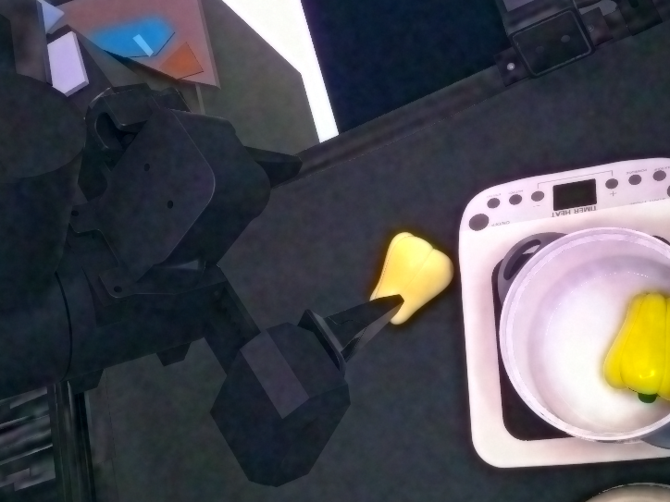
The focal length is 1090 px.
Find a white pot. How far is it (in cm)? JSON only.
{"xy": [562, 337], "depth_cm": 65.1}
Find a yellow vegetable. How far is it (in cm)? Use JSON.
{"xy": [644, 344], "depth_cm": 60.5}
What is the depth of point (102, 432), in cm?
81.0
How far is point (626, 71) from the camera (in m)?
0.74
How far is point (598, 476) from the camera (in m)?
0.65
